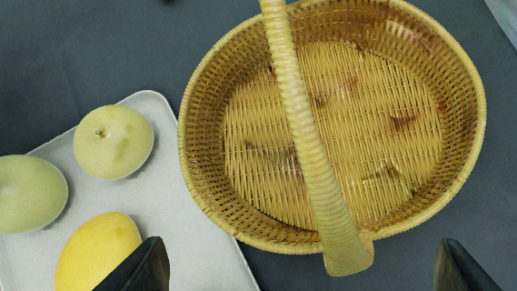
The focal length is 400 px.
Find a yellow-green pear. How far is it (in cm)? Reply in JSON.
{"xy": [96, 143], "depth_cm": 36.3}
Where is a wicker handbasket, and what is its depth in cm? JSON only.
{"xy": [324, 193], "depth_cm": 16.1}
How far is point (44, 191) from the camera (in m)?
0.38
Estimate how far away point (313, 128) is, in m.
0.15
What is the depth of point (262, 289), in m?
0.38
